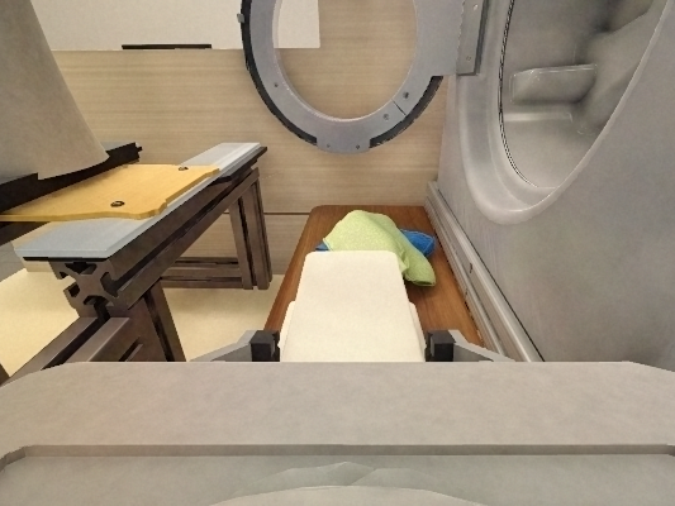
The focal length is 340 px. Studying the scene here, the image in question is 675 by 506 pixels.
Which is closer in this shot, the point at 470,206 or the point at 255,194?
the point at 470,206

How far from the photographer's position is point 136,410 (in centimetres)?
8.7

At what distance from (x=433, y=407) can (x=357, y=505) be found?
60 mm

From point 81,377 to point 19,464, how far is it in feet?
0.100

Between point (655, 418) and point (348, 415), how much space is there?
7.3cm

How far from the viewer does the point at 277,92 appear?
1.401 ft

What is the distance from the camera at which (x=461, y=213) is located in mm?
346

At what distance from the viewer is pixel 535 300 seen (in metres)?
0.195

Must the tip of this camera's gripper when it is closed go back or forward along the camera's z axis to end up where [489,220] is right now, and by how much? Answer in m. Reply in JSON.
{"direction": "forward", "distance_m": 0.106}

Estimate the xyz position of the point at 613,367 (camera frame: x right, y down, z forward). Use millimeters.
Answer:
(84, 35, 99)

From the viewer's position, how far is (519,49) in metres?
0.322

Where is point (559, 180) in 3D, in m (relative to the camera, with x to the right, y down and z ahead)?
(0.183, -0.060, 0.271)

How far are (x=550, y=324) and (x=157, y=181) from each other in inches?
12.45

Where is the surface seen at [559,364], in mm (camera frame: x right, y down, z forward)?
(69, 35, 102)

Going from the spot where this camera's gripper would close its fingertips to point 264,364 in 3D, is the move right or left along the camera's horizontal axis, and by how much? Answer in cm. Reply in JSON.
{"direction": "left", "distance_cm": 3.0}

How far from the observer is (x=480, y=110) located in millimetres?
348

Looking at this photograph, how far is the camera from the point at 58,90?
283mm

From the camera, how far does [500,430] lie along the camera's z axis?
0.075 meters

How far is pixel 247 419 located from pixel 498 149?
12.96 inches

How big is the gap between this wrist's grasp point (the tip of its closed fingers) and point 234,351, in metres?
0.054

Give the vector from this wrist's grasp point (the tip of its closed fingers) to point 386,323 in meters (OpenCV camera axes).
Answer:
(0.017, -0.009, 0.003)

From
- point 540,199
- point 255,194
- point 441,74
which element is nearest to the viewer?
point 540,199

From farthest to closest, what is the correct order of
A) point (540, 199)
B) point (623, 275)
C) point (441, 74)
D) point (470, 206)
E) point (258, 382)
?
point (441, 74), point (470, 206), point (540, 199), point (623, 275), point (258, 382)

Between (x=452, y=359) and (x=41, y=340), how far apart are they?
55.5 cm

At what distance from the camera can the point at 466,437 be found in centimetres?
7.4

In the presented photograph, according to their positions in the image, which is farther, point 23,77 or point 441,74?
point 441,74

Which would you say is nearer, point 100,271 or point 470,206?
point 100,271
